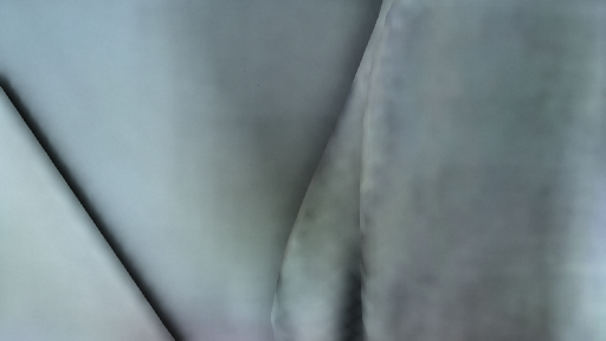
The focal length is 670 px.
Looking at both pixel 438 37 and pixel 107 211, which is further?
pixel 107 211

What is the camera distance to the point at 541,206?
0.095 meters

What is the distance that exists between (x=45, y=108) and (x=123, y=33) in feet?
0.057

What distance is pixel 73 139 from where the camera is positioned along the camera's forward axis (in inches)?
4.06

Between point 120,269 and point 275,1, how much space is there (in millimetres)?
50

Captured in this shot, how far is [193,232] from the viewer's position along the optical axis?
0.110 meters

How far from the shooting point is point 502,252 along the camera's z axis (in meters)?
0.098

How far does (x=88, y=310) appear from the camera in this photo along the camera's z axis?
110 mm

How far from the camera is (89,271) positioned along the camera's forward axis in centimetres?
10.7

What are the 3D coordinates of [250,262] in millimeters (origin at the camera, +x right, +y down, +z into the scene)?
(-9, 15, 112)

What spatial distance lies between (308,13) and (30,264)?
5.9 cm

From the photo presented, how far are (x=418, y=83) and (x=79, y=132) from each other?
52 millimetres

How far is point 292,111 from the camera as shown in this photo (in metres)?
0.102

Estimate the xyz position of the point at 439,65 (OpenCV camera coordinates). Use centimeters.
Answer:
(1.8, -1.4, 8.8)

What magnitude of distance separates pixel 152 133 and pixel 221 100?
0.012 meters

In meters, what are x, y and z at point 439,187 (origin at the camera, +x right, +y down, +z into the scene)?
(0.019, 0.002, 0.094)

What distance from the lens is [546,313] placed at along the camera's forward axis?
10.1cm

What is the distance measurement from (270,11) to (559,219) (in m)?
0.051

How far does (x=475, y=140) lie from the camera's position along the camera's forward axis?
92 millimetres
